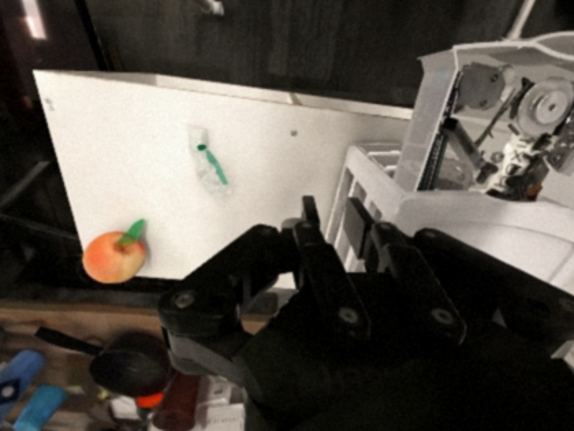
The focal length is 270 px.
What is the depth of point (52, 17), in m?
0.562
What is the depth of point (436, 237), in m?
0.117
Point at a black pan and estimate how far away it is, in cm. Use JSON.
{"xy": [125, 366], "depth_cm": 66.6}
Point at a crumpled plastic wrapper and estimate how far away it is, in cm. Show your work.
Location: (209, 168)
Opposite edges: (189, 124), (221, 196)
Size in the image = sqrt((221 - 189)**2 + (196 - 124)**2) = 79 px
Real size ~ 10.0 cm
Depth = focal length * real size / size in the image = 270 * 10.0 / 79 = 34.2 cm
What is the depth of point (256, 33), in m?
0.991
